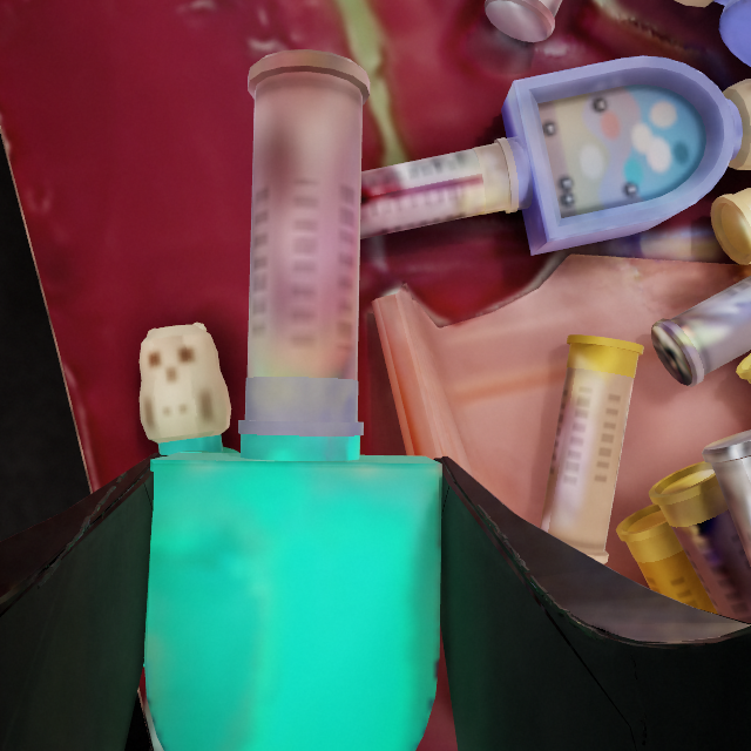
how far left-right is the tube @ [716, 331] relative to the hand
=> 11.8 centimetres to the right.
I want to know how far the purple toy @ [579, 128] is from the camera.
=> 23.8 centimetres.
Estimate how much forward motion is left before the fingertips draw level with the tube @ [716, 331].
=> 7.8 centimetres.
In order to align with the purple toy @ [579, 128], should the arm translate left or right?
=> Right.
